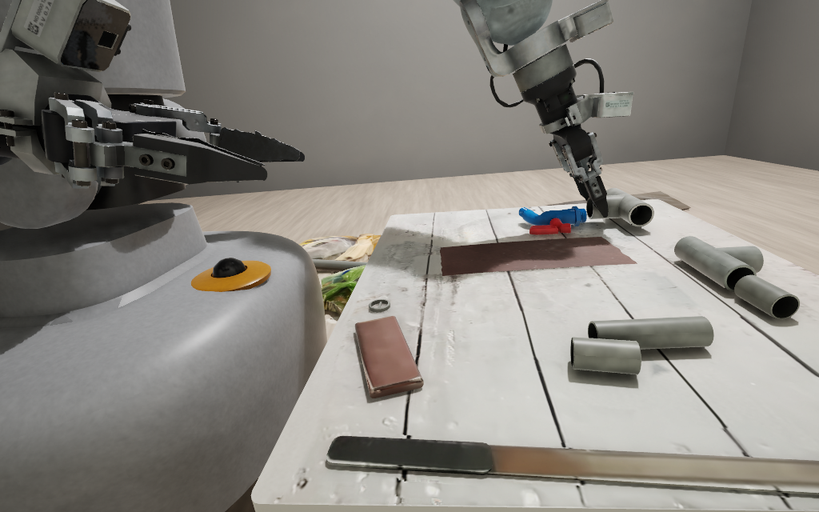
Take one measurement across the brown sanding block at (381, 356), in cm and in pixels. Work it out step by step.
True span ≈ 3.6 cm
Edge pixels: (362, 361), (410, 350)
Span in the image = √((410 - 362)² + (361 - 350)²) = 49 px
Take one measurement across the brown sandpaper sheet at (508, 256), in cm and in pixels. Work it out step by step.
True span ≈ 21.1 cm
Edge pixels: (441, 261), (620, 249)
Span in the image = √((620 - 441)² + (261 - 249)²) = 179 px
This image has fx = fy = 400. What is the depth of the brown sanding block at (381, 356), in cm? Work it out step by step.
Distance = focal length · true span / span in the image = 400 · 3.6 / 49 = 29.4 cm
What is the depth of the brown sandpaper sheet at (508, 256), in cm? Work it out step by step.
Distance = focal length · true span / span in the image = 400 · 21.1 / 179 = 47.2 cm
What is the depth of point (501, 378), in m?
0.275
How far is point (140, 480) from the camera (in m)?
0.347
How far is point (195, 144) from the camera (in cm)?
19.8
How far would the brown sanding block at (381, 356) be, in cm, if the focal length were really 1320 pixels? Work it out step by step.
Distance = focal length · true span / span in the image = 1320 · 3.6 / 49 = 97.0 cm
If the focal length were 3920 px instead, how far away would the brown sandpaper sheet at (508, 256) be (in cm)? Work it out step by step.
Distance = focal length · true span / span in the image = 3920 · 21.1 / 179 = 462.1 cm
